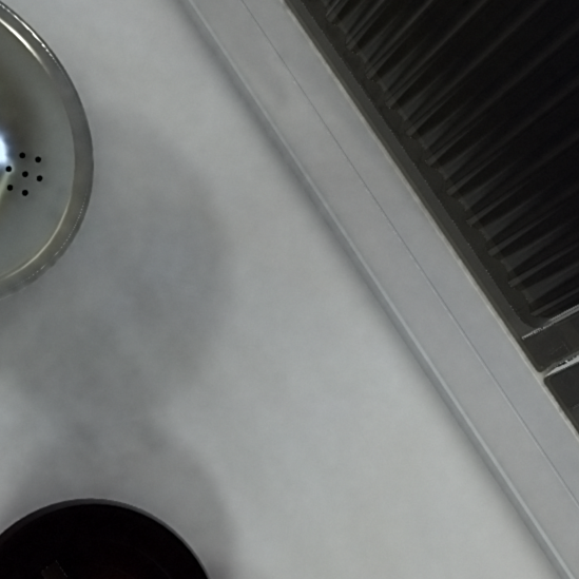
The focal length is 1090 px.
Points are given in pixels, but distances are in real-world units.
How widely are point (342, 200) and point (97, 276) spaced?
0.299 feet

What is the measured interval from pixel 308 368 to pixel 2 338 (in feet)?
0.338

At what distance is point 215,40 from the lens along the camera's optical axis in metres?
0.394

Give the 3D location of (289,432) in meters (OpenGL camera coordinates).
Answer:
(0.000, -0.046, -0.357)

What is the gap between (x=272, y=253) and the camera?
1.243 feet

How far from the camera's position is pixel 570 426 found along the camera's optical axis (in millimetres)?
346

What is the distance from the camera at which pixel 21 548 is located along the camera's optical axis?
259mm

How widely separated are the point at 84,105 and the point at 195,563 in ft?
0.546

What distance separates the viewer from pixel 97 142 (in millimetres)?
364

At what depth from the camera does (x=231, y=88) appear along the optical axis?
0.398m

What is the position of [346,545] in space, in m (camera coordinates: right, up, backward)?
(0.018, -0.081, -0.351)

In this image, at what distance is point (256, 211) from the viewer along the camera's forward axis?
38.2 centimetres

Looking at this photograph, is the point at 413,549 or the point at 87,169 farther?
the point at 413,549

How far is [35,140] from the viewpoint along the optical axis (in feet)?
1.019

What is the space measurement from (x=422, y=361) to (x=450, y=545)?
62mm

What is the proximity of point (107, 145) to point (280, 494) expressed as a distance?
0.424ft

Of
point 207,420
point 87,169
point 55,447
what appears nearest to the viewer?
point 87,169

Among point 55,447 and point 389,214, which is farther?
point 389,214

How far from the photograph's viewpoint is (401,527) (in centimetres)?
36.2

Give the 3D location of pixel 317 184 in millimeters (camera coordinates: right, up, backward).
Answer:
(10, 38, -387)

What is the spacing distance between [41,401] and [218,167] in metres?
0.108

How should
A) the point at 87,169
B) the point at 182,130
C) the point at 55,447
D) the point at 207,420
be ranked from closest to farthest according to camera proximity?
the point at 87,169, the point at 55,447, the point at 207,420, the point at 182,130

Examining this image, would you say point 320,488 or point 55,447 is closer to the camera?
point 55,447
